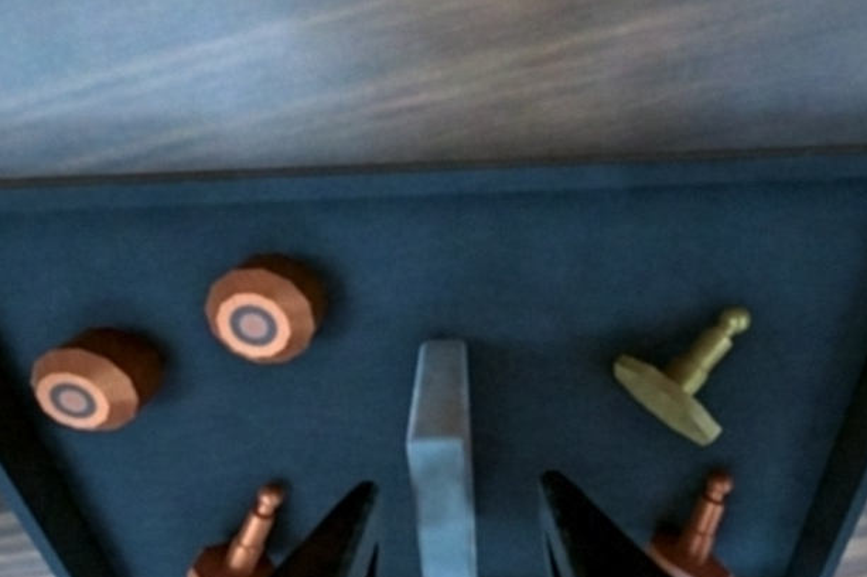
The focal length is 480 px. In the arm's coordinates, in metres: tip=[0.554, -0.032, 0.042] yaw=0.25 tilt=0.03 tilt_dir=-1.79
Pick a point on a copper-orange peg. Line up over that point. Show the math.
Copper-orange peg: at (696, 543)
Where the gripper would land: (458, 426)
Gap right in the picture ≈ 0.061 m
Gap up in the picture ≈ -0.033 m
Picture right, in the arm's axes = (cos(yaw), sin(yaw)) = (cos(0.25), sin(0.25)) = (0.969, 0.247)
Picture up, in the arm's axes = (-sin(yaw), cos(yaw)) = (-0.247, 0.969)
Move = gap right × picture right + gap up × picture up = 0.061 × (0.969, 0.247) + (-0.033) × (-0.247, 0.969) = (0.067, -0.017) m
Goal = tip + move = (0.554, -0.032) + (0.067, -0.017) = (0.621, -0.049) m
Length of the move = √(0.067² + (-0.017)²) = 0.069 m
Lined up to begin with (within 0.02 m)? 0.069 ≥ 0.02, so no
